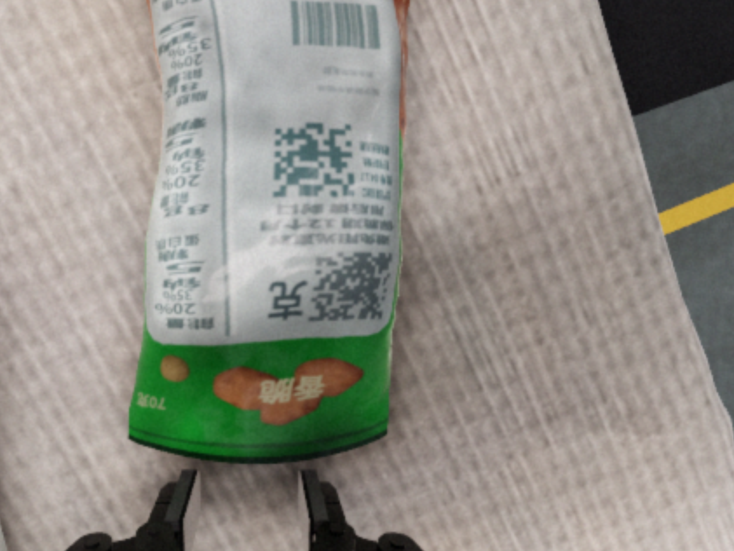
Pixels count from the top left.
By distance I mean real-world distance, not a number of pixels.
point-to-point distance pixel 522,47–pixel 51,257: 198 millimeters
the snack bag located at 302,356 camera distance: 162 millimeters
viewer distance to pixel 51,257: 165 millimeters
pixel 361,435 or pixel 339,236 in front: pixel 339,236
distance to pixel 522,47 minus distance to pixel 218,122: 57 millimeters
